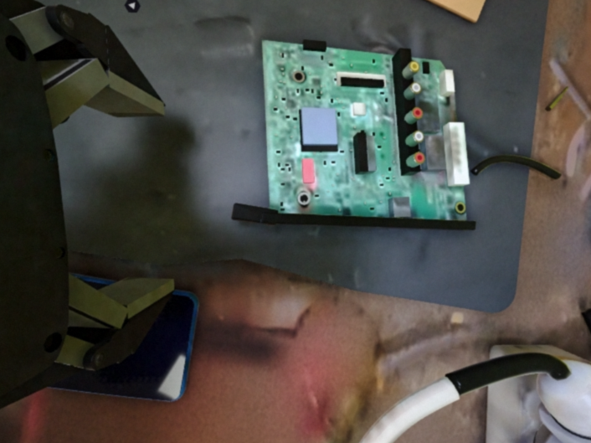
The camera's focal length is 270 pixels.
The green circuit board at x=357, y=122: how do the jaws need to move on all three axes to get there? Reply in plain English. Approximately 11.7 centimeters to the right, 5.4 centimeters up and 5.6 centimeters forward.
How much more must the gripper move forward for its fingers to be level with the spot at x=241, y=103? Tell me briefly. 5.7 centimeters.
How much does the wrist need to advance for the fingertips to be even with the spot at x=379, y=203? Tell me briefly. 4.9 centimeters along the approach axis.
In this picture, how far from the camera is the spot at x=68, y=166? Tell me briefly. Somewhere near 19.3 centimeters.
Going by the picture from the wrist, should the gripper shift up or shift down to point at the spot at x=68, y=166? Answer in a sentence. I'd say up.
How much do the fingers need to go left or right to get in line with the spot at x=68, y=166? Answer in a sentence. It comes to 8.6 centimeters to the left.
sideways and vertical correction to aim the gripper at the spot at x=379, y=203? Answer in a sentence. The offset is 13.4 centimeters to the right and 0.3 centimeters down.
